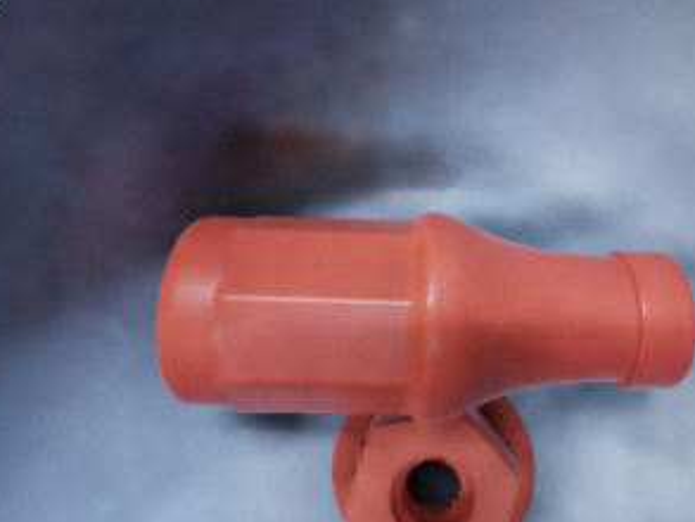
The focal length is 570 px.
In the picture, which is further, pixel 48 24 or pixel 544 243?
pixel 544 243

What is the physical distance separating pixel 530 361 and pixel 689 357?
2.2 cm

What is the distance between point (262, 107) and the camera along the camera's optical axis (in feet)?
0.289

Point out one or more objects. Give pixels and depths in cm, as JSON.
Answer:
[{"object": "red toy bottle", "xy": [425, 340], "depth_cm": 7.1}]

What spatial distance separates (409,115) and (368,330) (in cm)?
3.8

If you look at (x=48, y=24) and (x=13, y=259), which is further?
(x=13, y=259)

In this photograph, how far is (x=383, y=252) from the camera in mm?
77

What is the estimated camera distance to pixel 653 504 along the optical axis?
93 mm

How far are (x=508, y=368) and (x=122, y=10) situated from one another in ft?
0.204

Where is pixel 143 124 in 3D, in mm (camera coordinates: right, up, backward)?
(-27, 19, -81)

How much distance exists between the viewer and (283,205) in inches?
3.93

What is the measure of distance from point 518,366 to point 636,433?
0.037m

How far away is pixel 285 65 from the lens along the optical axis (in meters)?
0.083

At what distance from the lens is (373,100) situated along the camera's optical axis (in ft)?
0.297

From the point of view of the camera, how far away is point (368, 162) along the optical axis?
9.7cm

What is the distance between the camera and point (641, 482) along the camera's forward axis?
0.095 metres

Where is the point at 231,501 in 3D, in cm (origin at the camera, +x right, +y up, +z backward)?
(-1.8, -3.8, -10.5)
